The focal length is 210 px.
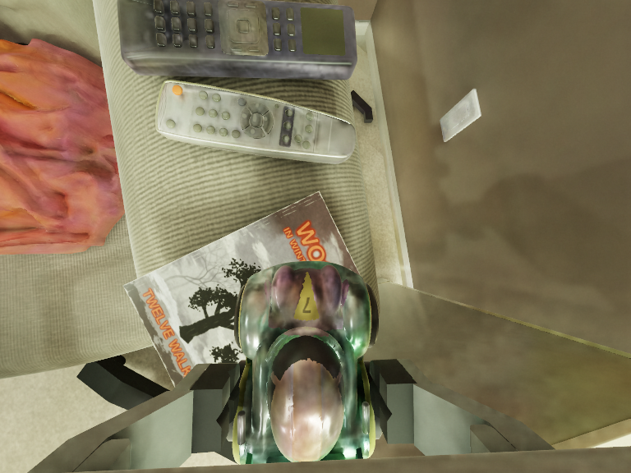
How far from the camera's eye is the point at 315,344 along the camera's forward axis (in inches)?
2.90

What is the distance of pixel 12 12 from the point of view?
0.35 metres

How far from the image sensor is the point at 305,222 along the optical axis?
6.87 inches

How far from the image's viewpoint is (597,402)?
19.3cm

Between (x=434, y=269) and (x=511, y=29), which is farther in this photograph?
(x=434, y=269)

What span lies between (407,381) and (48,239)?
1.825 ft

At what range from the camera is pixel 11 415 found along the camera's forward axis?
725 millimetres

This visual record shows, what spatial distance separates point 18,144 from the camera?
0.34 meters

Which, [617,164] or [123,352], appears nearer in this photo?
[617,164]

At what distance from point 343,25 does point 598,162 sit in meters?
0.44

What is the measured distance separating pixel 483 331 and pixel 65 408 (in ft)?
4.26

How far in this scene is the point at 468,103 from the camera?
0.52 meters

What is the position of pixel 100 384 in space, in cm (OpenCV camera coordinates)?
(-66.8, 46.1, 66.1)

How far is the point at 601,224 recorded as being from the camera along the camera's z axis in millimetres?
330

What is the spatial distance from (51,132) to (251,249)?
0.47 m

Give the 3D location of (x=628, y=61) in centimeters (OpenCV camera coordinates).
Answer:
(42.2, -23.6, 28.7)

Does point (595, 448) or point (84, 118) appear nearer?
point (595, 448)

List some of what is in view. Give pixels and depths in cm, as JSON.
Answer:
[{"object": "grey remote control", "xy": [277, 119], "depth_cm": 18.2}, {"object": "black angular bar", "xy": [357, 102], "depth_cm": 93.3}]
